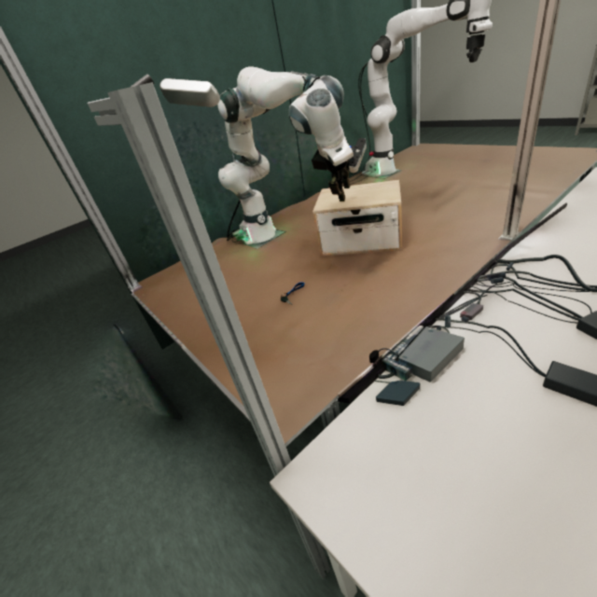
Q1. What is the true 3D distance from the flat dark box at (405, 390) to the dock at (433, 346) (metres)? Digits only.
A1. 0.16

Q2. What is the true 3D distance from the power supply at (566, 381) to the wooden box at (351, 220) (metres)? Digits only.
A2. 0.88

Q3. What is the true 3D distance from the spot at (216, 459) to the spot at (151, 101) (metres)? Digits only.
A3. 1.62

